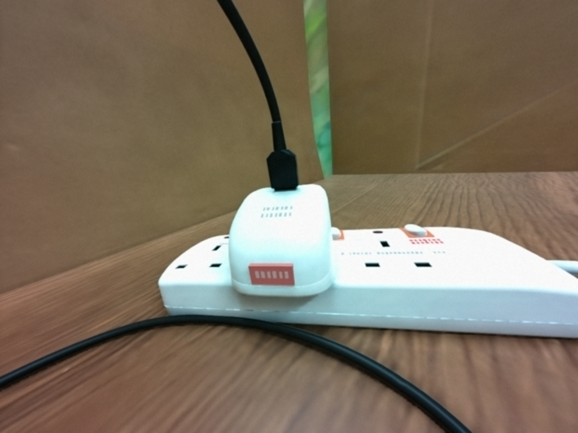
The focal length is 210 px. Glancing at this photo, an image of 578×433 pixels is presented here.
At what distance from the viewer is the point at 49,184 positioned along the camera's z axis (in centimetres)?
18.8

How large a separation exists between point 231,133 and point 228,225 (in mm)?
162

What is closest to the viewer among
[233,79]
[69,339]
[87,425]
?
[87,425]

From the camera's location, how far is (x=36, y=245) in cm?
18.0

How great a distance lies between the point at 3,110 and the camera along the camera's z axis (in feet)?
0.554

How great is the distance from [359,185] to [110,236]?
0.389 metres

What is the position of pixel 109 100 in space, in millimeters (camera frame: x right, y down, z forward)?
(-190, -124, 219)

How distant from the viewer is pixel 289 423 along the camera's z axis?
67 mm

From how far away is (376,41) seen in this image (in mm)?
435

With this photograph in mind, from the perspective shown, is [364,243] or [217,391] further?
[364,243]

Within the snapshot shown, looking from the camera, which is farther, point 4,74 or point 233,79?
point 233,79

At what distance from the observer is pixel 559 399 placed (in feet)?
0.216

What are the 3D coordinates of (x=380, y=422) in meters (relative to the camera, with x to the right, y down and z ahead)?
(0.029, 0.065, 0.065)

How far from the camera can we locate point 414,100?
1.399 feet

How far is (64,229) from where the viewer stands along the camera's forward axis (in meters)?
0.193

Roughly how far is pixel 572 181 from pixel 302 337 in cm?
43.7

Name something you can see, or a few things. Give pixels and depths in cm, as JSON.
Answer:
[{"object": "white charger plug", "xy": [267, 259], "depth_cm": 8.3}, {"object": "black charging cable", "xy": [315, 339], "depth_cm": 8.9}]

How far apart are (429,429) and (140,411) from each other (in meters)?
0.098
